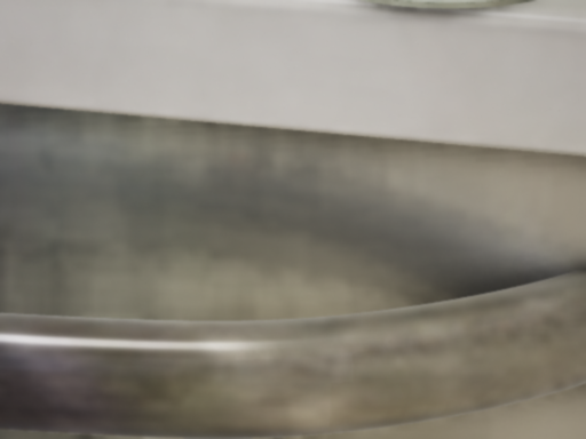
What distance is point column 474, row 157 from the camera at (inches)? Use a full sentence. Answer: Looking through the camera, point column 474, row 157 is about 18.7in away.
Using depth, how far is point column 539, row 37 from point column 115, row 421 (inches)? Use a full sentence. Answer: The distance separating point column 539, row 37 and point column 115, row 421 is roughly 5.6in.
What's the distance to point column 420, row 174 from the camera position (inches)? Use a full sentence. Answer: Point column 420, row 174 sits 18.9in from the camera.
